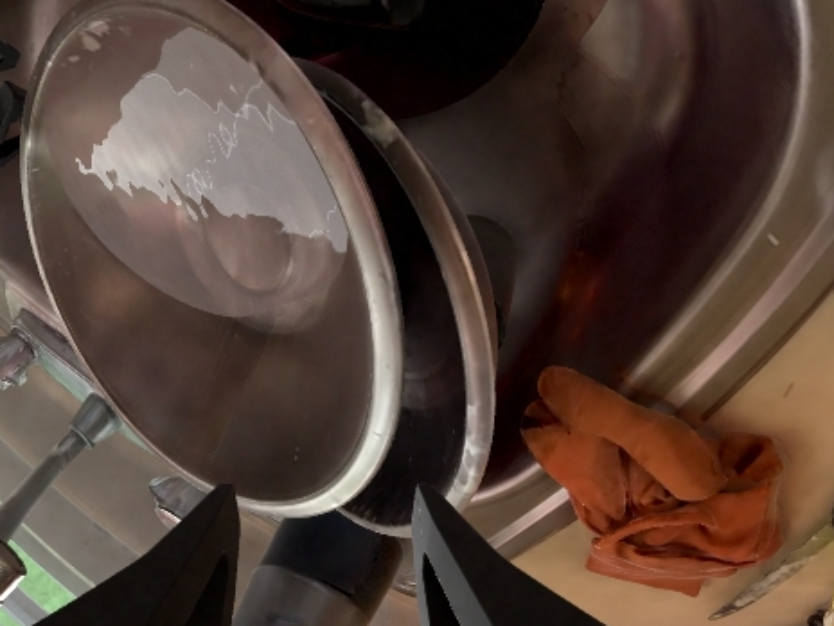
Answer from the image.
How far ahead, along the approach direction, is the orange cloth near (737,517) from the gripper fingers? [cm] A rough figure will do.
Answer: The orange cloth near (737,517) is 3 centimeters ahead.
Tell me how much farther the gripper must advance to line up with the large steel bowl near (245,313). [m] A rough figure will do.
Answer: Still 0.21 meters.
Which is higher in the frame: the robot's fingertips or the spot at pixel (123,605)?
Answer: In the frame, the robot's fingertips appear higher than the spot at pixel (123,605).
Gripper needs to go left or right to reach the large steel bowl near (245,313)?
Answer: I'd say left.
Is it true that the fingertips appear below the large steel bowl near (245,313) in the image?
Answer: Yes.
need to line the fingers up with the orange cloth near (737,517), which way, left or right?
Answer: I'd say right.
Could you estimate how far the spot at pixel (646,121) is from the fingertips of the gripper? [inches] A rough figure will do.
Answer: Approximately 11 inches.
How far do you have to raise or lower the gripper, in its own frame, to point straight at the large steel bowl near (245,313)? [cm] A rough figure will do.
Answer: It's 5 centimeters down.
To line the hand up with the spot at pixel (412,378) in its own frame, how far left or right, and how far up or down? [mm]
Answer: Go 48 millimeters to the right and 77 millimeters down.
